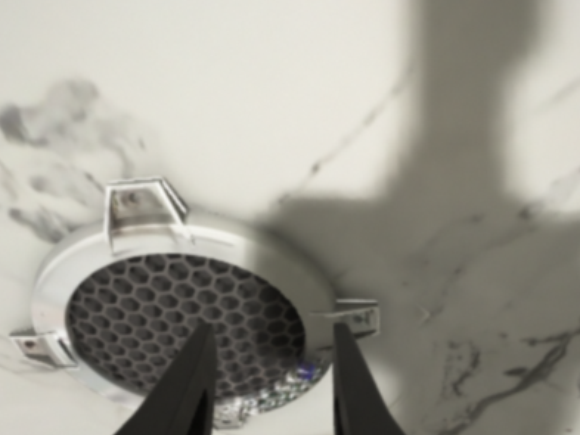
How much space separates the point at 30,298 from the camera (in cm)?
20.4

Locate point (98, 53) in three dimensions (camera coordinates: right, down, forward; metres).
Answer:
(-0.050, -0.042, 0.144)

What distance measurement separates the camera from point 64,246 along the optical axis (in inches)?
7.12

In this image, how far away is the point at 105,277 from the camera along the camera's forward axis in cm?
19.2

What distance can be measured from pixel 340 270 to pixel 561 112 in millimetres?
85

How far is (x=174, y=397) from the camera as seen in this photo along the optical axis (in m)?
0.102

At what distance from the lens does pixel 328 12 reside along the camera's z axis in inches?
5.31

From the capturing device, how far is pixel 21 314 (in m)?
0.210

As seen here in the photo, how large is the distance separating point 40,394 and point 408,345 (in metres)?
0.162

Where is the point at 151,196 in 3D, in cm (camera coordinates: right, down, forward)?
(-4.3, -0.6, 16.9)

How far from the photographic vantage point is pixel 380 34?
13.8 cm

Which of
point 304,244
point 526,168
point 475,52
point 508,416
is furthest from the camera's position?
point 508,416

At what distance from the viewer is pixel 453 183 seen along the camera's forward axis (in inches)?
6.52

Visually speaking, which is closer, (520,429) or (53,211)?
(53,211)

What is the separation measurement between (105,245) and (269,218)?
0.053m

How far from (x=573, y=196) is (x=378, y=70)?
7.6 centimetres

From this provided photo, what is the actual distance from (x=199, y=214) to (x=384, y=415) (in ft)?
0.319

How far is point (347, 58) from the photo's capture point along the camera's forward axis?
0.142 m

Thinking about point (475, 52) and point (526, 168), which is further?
point (526, 168)

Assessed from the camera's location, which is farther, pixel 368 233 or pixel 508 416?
pixel 508 416

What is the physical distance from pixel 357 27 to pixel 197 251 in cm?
8.5

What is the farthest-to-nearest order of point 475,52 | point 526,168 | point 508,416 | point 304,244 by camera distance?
point 508,416, point 304,244, point 526,168, point 475,52

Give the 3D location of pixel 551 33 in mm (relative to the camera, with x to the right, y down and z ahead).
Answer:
(66, -47, 136)
